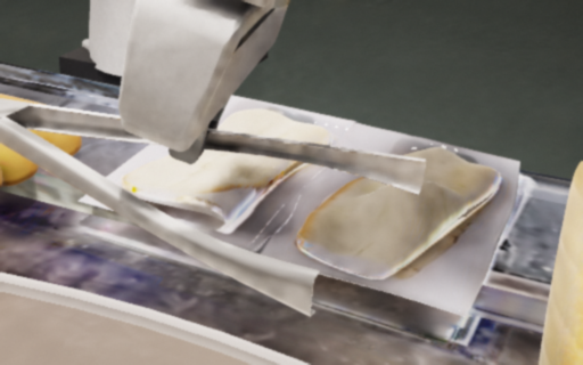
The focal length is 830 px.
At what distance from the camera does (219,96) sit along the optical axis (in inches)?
16.47

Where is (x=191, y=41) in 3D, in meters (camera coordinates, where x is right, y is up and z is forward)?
(-0.044, 0.062, 0.368)

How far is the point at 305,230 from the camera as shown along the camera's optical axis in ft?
1.928

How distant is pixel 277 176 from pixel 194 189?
0.087 meters

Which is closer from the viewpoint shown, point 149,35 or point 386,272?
point 149,35

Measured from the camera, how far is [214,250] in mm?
375

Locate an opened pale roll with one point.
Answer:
(404, 227)

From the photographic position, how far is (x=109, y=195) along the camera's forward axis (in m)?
0.416

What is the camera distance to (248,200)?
2.022ft

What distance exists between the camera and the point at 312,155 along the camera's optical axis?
492 millimetres

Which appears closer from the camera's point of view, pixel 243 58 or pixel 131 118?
pixel 131 118

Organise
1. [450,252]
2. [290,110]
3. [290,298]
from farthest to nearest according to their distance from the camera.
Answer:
[290,110], [450,252], [290,298]

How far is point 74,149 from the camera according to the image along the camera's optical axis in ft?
2.256

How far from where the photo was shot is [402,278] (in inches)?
21.70

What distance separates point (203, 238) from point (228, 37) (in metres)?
0.092

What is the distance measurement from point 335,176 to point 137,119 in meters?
0.331

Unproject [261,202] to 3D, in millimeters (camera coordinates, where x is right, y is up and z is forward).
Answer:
(-23, -15, 644)

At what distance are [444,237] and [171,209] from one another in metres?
0.204
